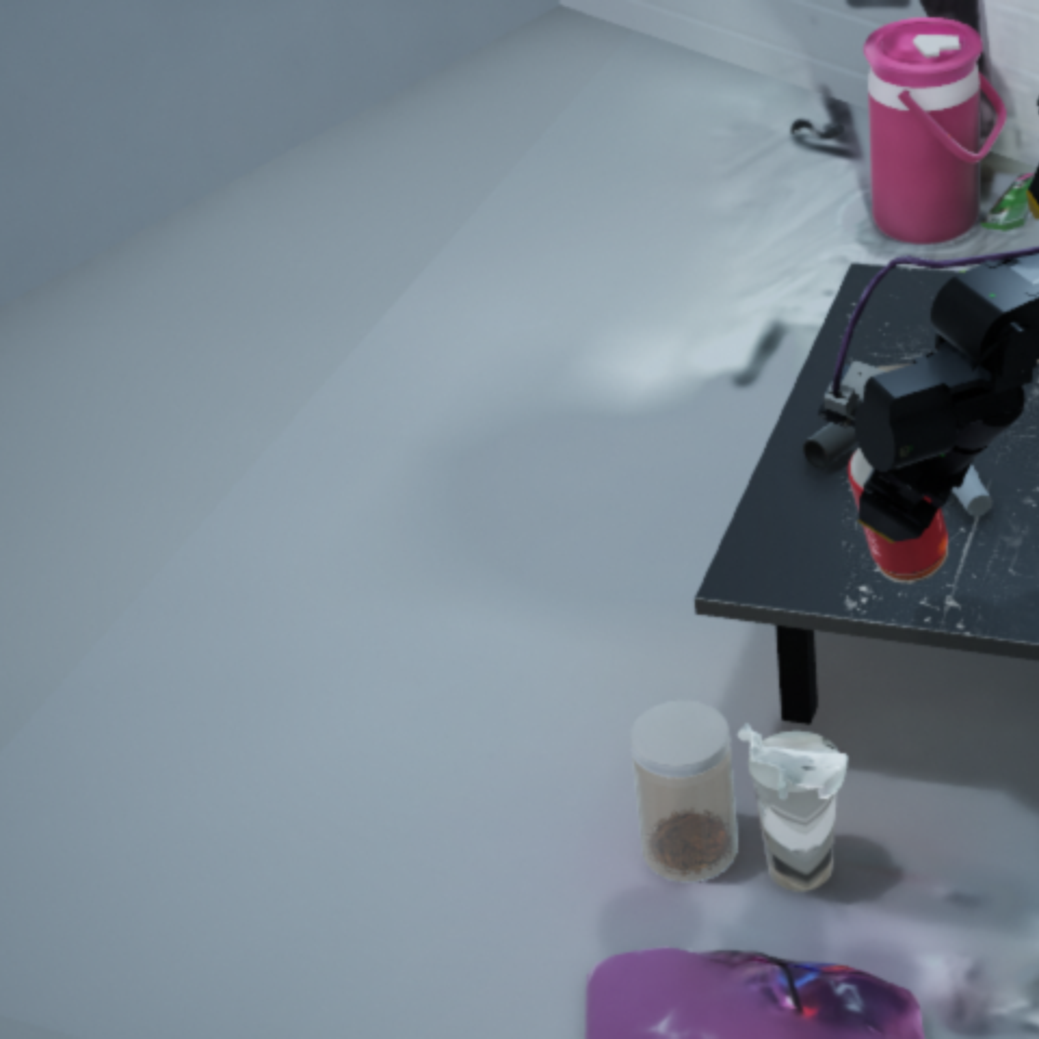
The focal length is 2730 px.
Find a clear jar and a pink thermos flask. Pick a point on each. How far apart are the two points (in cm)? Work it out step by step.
Clear jar: at (704, 817), depth ≈ 243.6 cm
Pink thermos flask: at (916, 122), depth ≈ 324.0 cm
Offset in the image plane ≈ 79.2 cm
Depth offset = 324.0 − 243.6 = 80.4 cm
Straight-line distance = √(offset in the image plane² + depth offset²) = √(79.2² + 80.4²) = 112.9 cm
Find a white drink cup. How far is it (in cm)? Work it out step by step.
Position in the image: (801, 769)
Edge pixels: (774, 880), (795, 731)
Size in pixels = √((795 − 774)² + (880 − 731)²) = 150 px
Actual size ≈ 14.1 cm
Distance from the camera = focal length × actual size / size in pixels = 2730 × 14.1 / 150 = 256.6 cm
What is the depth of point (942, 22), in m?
3.29
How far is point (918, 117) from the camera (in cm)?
321.8
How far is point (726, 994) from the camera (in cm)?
230.8
